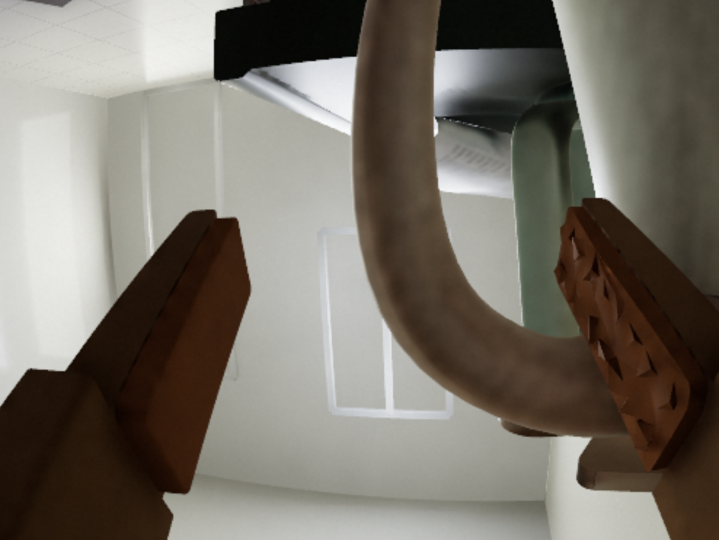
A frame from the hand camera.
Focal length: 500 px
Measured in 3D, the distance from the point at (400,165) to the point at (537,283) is 18 centimeters.
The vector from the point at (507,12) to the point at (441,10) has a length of 3 centimeters.
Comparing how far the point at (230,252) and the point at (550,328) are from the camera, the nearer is the point at (230,252).
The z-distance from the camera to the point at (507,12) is 21 centimeters.
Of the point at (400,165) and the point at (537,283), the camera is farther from the point at (537,283).
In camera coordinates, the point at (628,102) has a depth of 9 centimeters.
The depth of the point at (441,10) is 22 centimeters.
